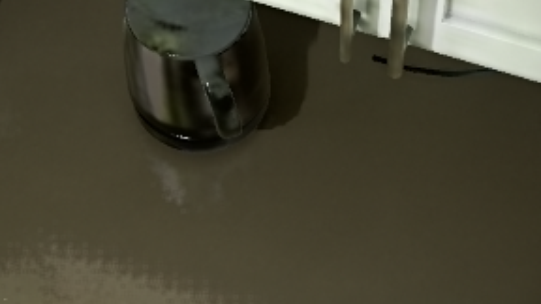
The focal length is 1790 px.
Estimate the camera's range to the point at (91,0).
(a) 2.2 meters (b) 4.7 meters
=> (a)
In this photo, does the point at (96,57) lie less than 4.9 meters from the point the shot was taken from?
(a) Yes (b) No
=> (a)
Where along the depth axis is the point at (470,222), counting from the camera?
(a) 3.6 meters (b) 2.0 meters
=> (b)
